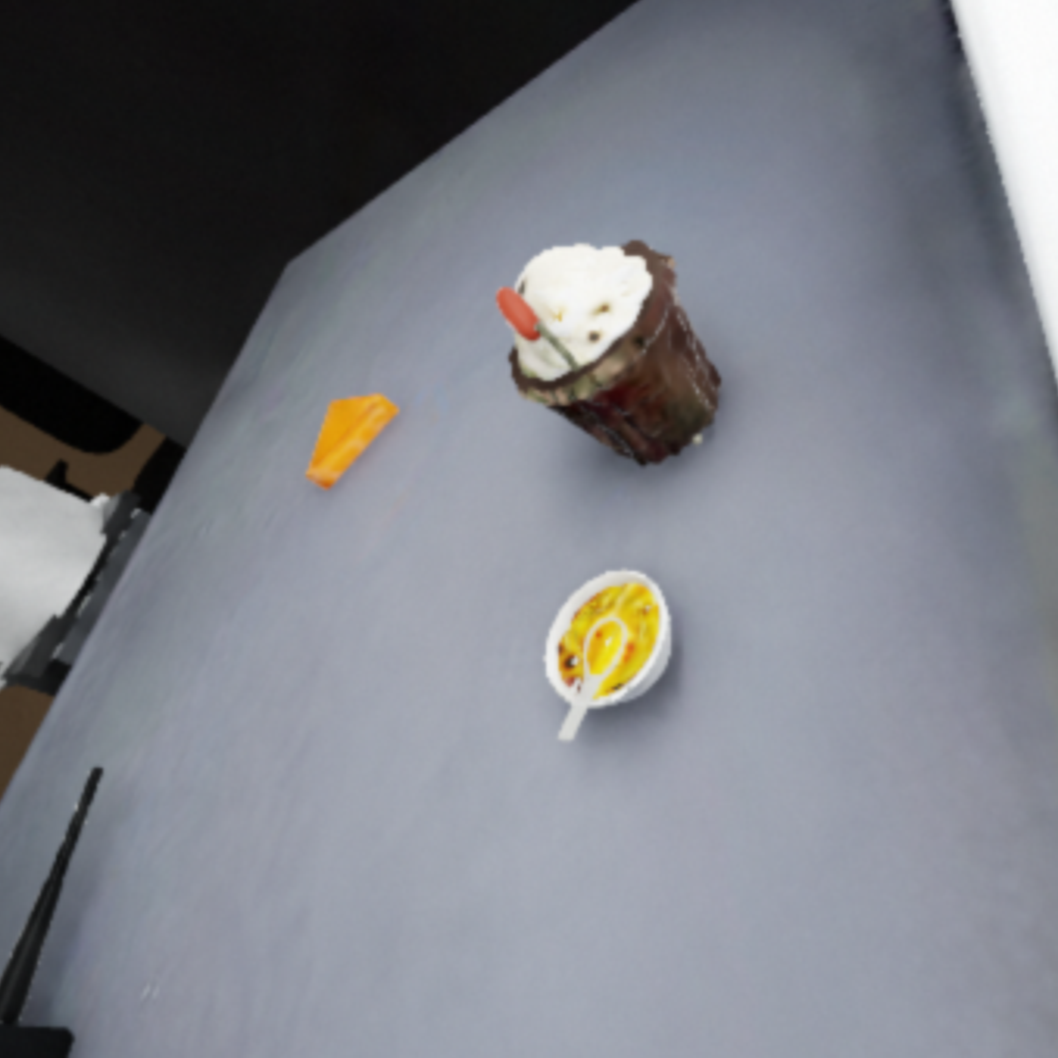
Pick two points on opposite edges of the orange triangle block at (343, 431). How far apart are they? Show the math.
Physical size ≈ 5.8 cm
Edges: (306, 473), (377, 393)
Size in pixels = √((377 − 306)² + (473 − 393)²) = 107 px
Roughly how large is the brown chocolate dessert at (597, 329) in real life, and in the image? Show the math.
Physical size ≈ 7.2 cm
Edges: (565, 246), (650, 464)
Size in pixels = √((650 − 565)² + (464 − 246)²) = 234 px
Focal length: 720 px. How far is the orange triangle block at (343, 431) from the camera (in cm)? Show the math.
Distance = focal length × physical size ÷ size in pixels = 720 × 5.8 ÷ 107 = 39.0 cm
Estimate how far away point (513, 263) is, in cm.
40.2
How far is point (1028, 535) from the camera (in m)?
0.159
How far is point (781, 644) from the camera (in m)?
0.182
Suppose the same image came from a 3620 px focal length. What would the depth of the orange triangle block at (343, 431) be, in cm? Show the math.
Distance = focal length × physical size ÷ size in pixels = 3620 × 5.8 ÷ 107 = 196.2 cm
